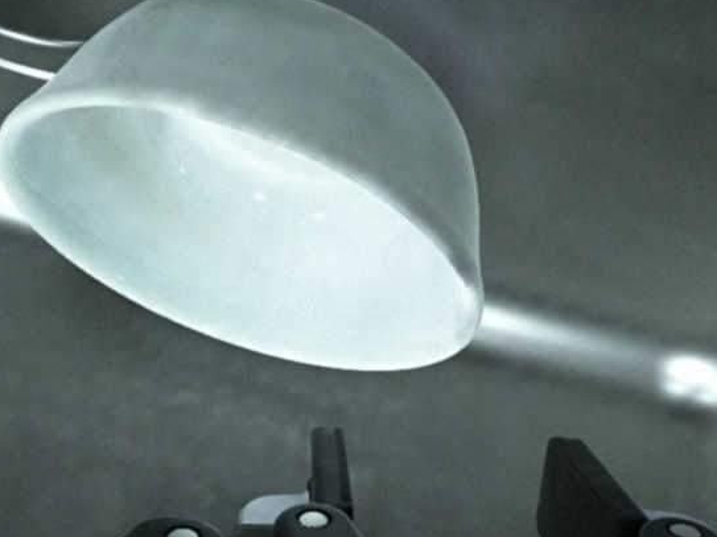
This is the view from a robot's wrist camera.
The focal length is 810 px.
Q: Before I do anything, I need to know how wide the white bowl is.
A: 91 mm.
